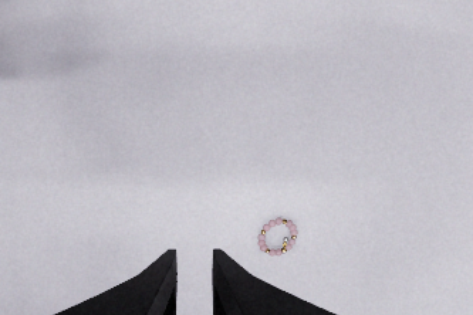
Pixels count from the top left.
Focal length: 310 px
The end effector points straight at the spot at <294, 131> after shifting 5.9 cm to the right and 3.1 cm up.
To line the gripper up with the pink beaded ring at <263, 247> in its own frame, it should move 4.3 cm to the right and 4.0 cm down.
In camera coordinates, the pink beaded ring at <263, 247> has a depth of 18.3 cm.
